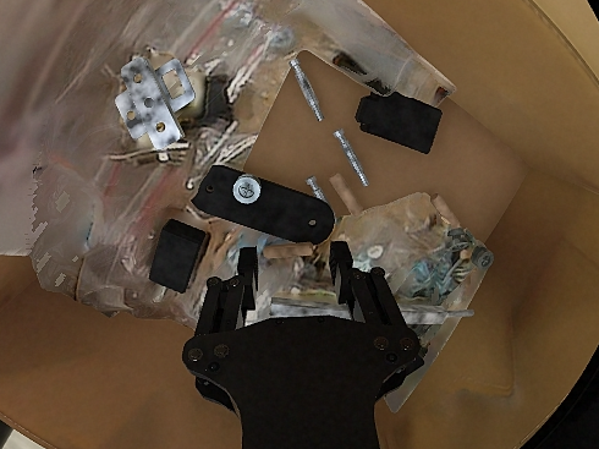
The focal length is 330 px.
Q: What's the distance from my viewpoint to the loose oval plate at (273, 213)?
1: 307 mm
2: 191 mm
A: 2
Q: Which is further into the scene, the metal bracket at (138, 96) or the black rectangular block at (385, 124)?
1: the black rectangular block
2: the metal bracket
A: 1
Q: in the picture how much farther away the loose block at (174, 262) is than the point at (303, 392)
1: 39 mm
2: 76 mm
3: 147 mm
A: 2
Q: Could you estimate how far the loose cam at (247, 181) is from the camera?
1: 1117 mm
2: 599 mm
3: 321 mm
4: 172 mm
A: 4
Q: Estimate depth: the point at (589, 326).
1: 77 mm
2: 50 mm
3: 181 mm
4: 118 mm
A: 4
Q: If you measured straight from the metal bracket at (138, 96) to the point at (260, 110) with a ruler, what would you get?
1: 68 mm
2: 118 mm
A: 1
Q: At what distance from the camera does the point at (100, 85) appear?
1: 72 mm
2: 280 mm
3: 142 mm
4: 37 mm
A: 3
